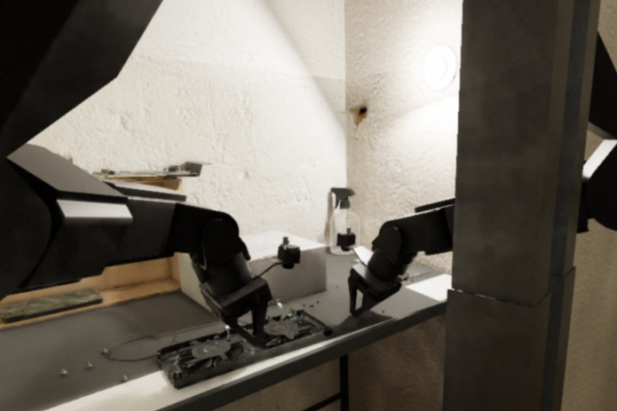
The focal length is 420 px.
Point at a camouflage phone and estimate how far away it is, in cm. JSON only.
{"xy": [19, 315], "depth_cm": 72.2}
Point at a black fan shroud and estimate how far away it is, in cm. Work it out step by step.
Location: (213, 345)
Opposite edges: (162, 369), (315, 317)
Apparent span = sqrt((315 - 162)**2 + (369 - 317)**2) = 162 px
Physical span ~ 24.6 cm
Depth = focal length * physical span / apparent span = 420 * 24.6 / 162 = 63.8 cm
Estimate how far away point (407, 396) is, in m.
1.189
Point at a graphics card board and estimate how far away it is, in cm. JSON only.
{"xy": [195, 168], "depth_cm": 87.9}
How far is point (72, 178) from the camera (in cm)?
32.0
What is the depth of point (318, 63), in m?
1.097
